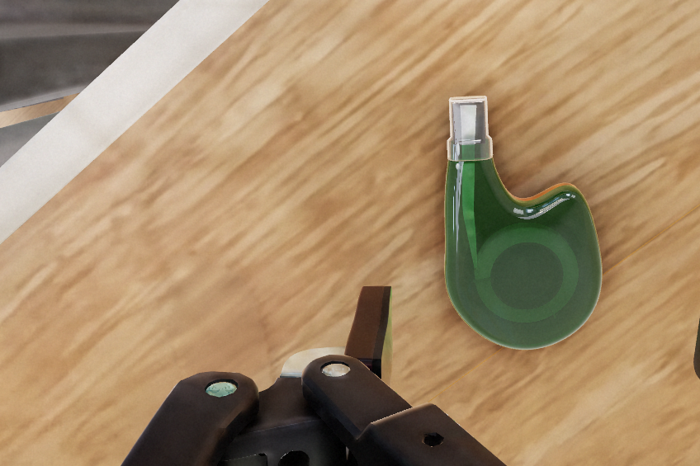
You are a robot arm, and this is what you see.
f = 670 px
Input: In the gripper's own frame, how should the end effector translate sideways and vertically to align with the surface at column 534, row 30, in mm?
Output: Move 5 millimeters right and 66 millimeters up.
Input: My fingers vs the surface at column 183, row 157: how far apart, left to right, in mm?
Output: Best guess: 107 millimeters left.
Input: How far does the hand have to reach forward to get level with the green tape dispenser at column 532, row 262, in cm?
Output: The green tape dispenser at column 532, row 262 is 4.2 centimeters ahead.
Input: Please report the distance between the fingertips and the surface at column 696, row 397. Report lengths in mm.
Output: Around 111 millimeters to the surface at column 696, row 397.
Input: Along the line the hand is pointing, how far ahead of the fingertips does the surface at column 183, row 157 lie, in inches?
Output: That'd be 2.4 inches.
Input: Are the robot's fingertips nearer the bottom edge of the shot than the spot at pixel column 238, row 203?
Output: Yes.
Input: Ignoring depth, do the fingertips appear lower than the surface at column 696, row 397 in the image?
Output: No.
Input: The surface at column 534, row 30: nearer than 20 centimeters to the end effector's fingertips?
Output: yes
